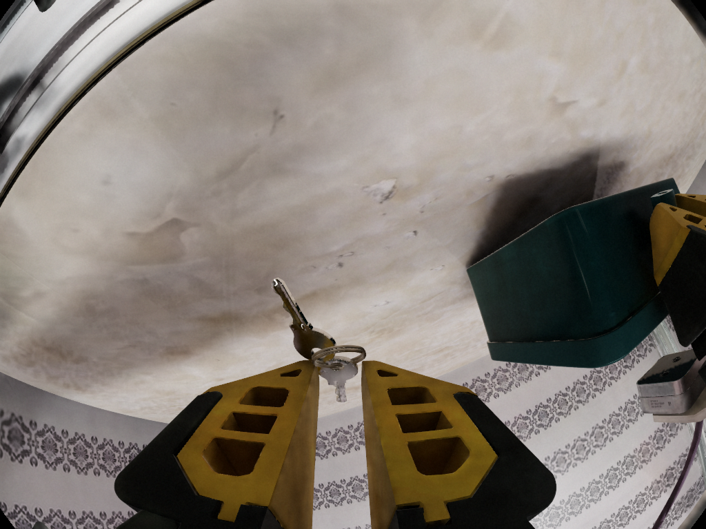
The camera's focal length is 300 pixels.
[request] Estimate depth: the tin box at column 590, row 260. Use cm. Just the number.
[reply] 10.2
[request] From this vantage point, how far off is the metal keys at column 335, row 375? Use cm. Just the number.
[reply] 9.2
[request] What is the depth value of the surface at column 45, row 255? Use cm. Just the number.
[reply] 9.2
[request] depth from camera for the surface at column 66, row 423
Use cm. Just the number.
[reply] 25.5
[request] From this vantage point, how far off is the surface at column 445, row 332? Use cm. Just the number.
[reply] 34.6
